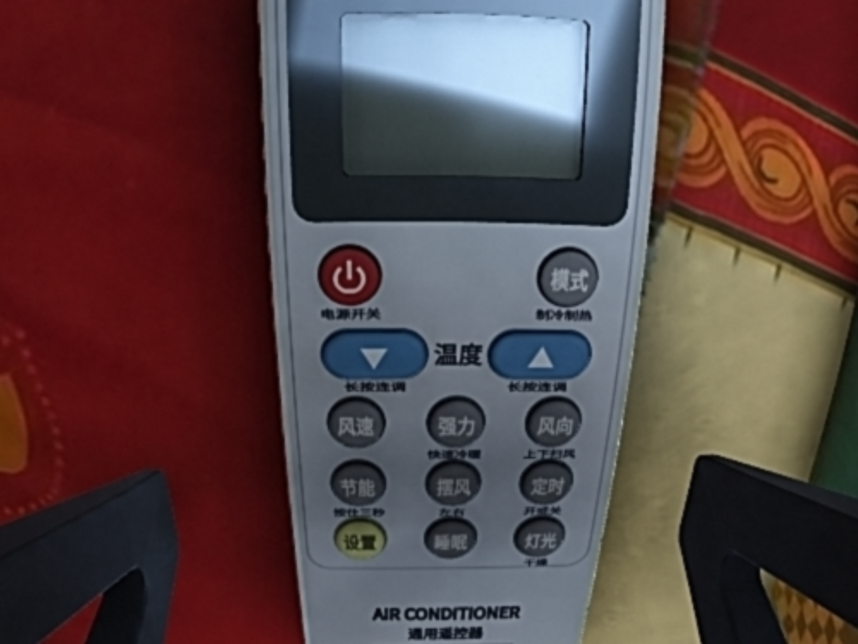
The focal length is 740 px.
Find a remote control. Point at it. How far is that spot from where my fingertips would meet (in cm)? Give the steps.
Where the fingertips would meet: at (429, 507), depth ≈ 9.9 cm
Remote control: at (450, 316), depth ≈ 10.4 cm
Forward = object depth − fingertip depth = 10.4 − 9.9 = 0.5 cm
Right of the fingertips ≈ 0.3 cm
Down from the fingertips ≈ -2.6 cm
Distance = √(forward² + right² + down²) = √(0.5² + 0.3² + (-2.6)²) = 2.7 cm
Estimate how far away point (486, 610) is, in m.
0.132
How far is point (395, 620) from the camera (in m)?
0.133
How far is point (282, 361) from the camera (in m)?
0.108
